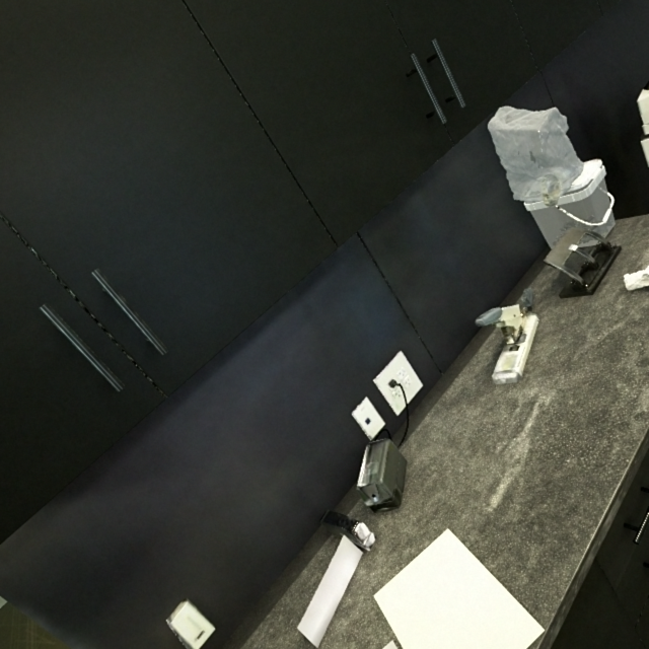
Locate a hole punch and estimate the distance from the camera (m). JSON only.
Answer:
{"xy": [600, 265], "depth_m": 1.492}

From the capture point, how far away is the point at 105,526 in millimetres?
982

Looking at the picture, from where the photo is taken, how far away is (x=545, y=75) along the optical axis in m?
1.814

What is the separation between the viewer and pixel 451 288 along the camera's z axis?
1.542 metres

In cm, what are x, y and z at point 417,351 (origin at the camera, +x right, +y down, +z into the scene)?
(29.6, 8.6, 146.1)

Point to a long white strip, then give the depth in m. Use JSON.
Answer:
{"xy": [344, 559], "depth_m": 1.085}

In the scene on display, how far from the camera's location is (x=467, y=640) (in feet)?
2.711

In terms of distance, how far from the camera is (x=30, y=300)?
63.7 cm

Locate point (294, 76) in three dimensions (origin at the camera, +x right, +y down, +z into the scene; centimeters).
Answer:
(-5.6, -46.3, 85.5)

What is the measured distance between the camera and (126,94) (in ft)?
2.296

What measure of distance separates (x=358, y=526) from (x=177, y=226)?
812 millimetres

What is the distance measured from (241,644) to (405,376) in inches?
32.37

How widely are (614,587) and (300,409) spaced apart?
2.559 feet

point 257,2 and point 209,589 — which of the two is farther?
point 209,589

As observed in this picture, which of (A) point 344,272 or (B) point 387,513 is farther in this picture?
(A) point 344,272

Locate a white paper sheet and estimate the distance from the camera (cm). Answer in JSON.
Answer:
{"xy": [436, 580], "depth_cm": 95.2}

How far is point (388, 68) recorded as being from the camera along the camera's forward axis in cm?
97.6

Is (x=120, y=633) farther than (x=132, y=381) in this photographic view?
Yes

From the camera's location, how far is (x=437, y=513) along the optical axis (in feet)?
3.570

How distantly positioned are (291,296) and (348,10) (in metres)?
0.645
